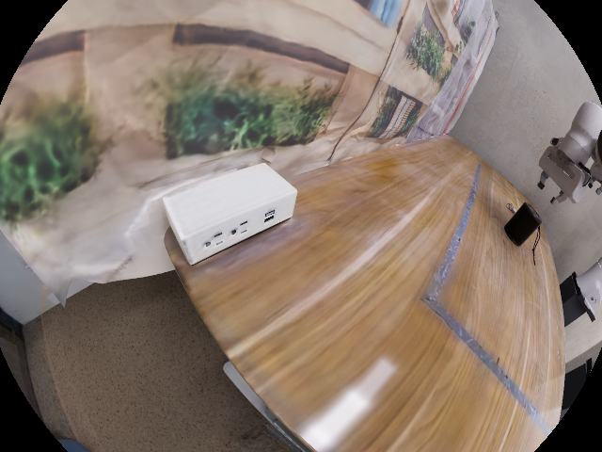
- d(point (546, 247), the black speaker at (526, 213)): 415 millimeters
- range to the white box at (251, 212): 223 millimeters
- the black speaker at (526, 213) camera depth: 366 millimeters
- estimated depth of point (374, 189): 387 millimeters
- point (123, 175) range from camera: 165 millimeters
